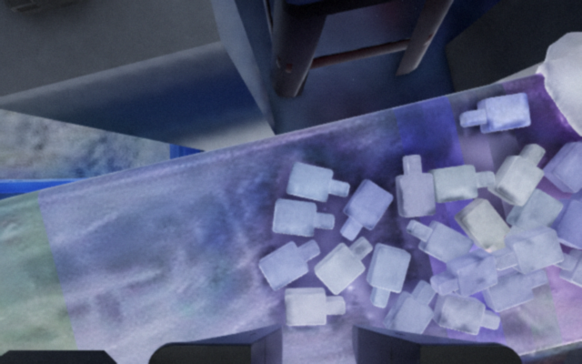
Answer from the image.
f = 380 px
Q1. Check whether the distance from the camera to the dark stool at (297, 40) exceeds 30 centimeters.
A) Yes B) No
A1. A

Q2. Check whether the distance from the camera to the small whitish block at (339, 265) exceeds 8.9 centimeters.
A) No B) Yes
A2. B

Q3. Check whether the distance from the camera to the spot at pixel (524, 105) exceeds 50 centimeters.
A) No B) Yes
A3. A

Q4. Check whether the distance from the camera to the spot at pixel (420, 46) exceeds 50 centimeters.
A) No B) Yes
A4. B

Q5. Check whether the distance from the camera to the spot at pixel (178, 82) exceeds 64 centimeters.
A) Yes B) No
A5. B

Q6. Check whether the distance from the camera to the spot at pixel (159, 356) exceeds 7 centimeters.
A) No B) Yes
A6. B

